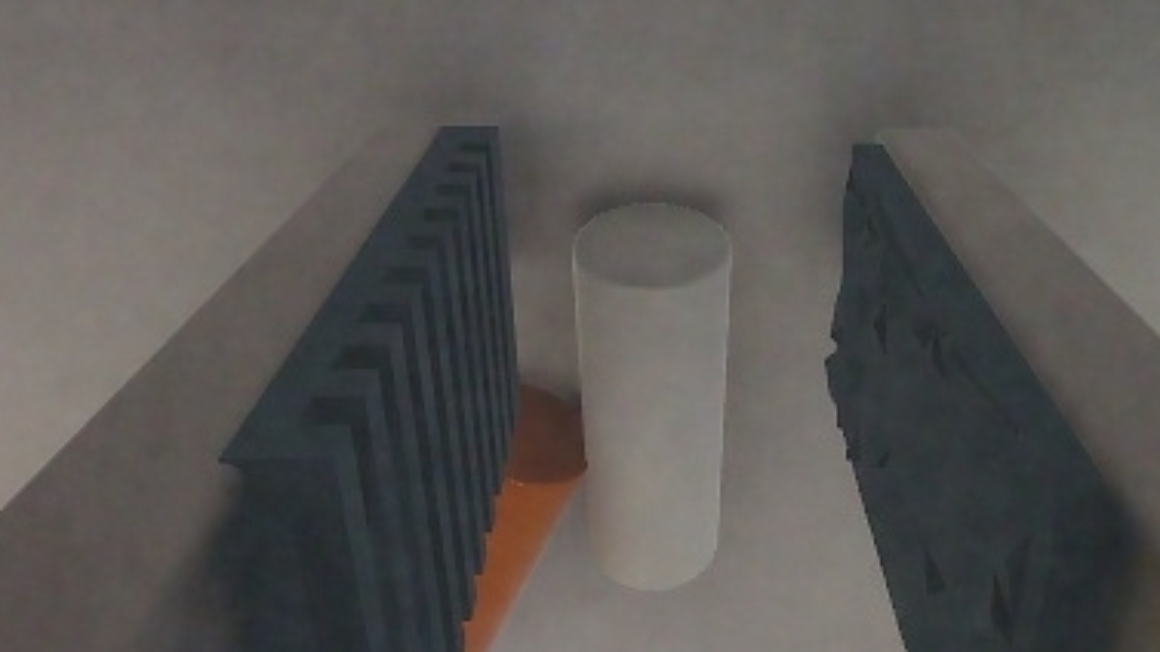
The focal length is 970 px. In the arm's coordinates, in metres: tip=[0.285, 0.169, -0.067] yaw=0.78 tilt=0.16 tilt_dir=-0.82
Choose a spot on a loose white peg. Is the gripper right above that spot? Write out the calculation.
Loose white peg: pixel (669, 469)
Spot straight below the gripper: (667, 166)
Gap right in the image: about 0.000 m
Gap up in the image: about -0.025 m
Image right, in the arm's axes = (cos(yaw), sin(yaw)) = (cos(0.78), sin(0.78)) = (0.711, 0.703)
Image up, in the arm's axes = (-sin(yaw), cos(yaw)) = (-0.703, 0.711)
Move = gap right * image right + gap up * image up = 0.000 * (0.711, 0.703) + (-0.025) * (-0.703, 0.711) = (0.018, -0.018) m
New position = tip + move = (0.285, 0.169) + (0.018, -0.018) = (0.303, 0.151) m
Distance to move = sqrt(0.018^2 + (-0.018)^2) = 0.025 m
Lined up (within 0.02 m)? 0.025 >= 0.02, so no
